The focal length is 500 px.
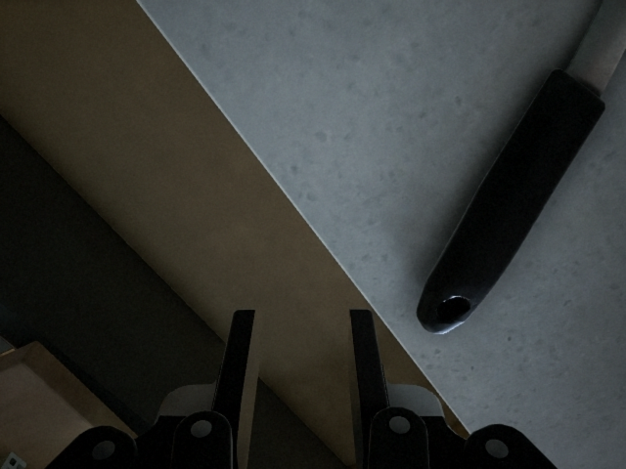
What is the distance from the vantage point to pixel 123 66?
383 mm

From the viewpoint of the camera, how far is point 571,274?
241 mm

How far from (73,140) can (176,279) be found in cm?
15.4

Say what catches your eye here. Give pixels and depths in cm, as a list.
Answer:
- black spatula (548, 161): 19.5 cm

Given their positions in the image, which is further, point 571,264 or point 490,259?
point 571,264

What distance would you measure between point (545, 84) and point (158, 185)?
0.33 m

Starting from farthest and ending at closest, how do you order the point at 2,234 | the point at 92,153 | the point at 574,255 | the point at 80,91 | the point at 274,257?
the point at 274,257 > the point at 92,153 > the point at 80,91 > the point at 2,234 > the point at 574,255

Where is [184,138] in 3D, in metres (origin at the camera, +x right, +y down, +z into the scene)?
(-0.105, -0.079, 0.411)

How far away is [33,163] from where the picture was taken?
0.41 m

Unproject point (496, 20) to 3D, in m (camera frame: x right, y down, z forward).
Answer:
(0.067, -0.079, 0.185)

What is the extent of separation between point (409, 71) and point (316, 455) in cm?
49.1

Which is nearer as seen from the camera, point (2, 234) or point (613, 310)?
point (613, 310)

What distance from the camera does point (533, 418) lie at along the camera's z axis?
29.2cm

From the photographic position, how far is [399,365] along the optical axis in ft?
1.75

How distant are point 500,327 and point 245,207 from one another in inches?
9.89

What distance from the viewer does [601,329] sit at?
0.26m

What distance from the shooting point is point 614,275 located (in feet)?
0.79

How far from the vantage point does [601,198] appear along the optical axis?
221 mm
